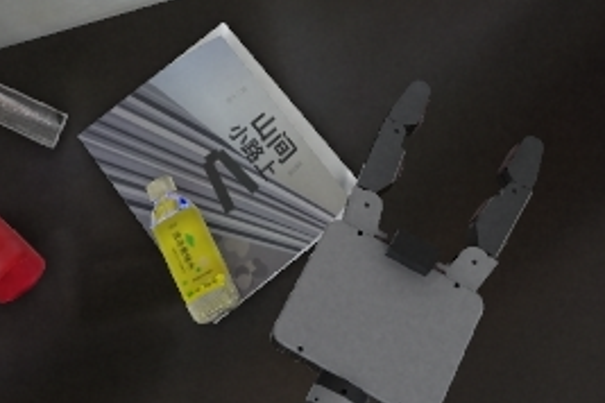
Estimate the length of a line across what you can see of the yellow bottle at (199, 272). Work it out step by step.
Physical span ≈ 15.5 cm
Edges: (163, 195), (221, 316)
Apparent span = √((221 - 163)² + (316 - 195)²) = 134 px
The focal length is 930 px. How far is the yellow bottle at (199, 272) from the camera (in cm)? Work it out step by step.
Depth = focal length · physical span / apparent span = 930 · 15.5 / 134 = 107.6 cm
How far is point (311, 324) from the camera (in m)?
0.814
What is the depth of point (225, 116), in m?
1.134
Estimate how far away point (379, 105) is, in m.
1.095
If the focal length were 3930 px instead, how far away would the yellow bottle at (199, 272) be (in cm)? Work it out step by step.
Depth = focal length · physical span / apparent span = 3930 · 15.5 / 134 = 454.6 cm
